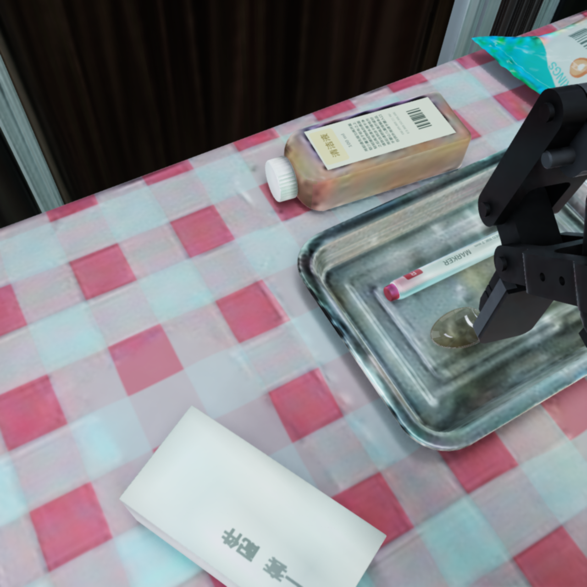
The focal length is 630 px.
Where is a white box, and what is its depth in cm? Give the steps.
Location: (259, 518)
Opposite edges: (214, 577), (287, 468)
Span in pixels = sqrt((287 - 214)^2 + (577 - 468)^2) = 131 px
True span: about 6.9 cm
Distance = focal length * true span / span in pixels = 630 * 6.9 / 131 = 33.2 cm
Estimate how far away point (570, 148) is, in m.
0.17
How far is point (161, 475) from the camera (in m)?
0.34
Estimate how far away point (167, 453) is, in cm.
34.8
